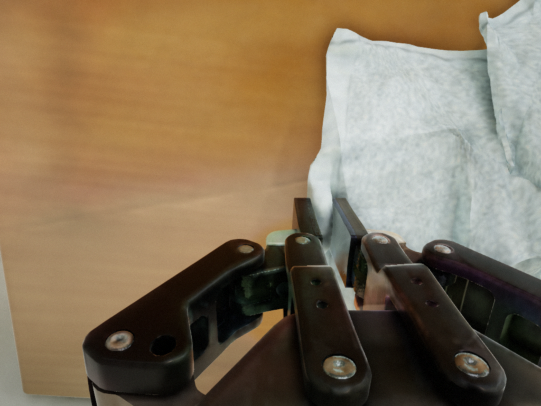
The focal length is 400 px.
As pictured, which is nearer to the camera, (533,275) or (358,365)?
(358,365)

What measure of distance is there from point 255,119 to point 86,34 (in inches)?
3.87

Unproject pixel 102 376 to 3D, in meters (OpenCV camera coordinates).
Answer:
(-0.034, 0.035, 0.080)

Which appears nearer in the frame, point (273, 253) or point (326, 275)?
point (326, 275)

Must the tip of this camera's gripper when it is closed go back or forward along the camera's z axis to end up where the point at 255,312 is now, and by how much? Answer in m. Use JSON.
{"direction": "back", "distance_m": 0.050}

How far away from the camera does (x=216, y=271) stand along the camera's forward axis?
0.109 metres

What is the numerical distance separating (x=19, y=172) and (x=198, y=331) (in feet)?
0.611

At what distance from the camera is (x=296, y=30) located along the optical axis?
0.689ft

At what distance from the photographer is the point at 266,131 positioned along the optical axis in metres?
0.230

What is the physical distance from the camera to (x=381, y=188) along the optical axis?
0.171 meters

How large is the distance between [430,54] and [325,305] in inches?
5.97

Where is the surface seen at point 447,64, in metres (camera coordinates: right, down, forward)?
(0.084, -0.066, 0.188)

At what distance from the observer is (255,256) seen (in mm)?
117

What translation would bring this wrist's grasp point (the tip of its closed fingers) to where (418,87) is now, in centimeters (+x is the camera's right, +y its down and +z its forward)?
(4.7, -6.0, 0.7)

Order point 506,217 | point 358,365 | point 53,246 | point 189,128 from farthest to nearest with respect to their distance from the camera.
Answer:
point 53,246
point 189,128
point 506,217
point 358,365

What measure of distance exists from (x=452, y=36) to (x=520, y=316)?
0.529ft

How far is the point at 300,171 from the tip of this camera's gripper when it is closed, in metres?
0.072

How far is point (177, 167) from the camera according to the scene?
23.6 cm

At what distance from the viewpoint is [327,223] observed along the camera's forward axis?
0.527ft

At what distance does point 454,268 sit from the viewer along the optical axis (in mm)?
116

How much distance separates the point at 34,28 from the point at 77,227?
11.4 centimetres

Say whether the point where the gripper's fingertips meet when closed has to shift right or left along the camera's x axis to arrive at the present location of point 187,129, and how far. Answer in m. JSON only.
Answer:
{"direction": "left", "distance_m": 0.068}

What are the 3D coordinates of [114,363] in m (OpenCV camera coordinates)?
(-0.031, 0.032, 0.079)

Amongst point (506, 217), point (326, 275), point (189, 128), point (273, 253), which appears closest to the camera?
point (326, 275)

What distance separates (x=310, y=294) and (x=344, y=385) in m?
0.027

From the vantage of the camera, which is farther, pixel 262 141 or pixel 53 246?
pixel 53 246

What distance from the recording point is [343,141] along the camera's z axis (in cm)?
16.7
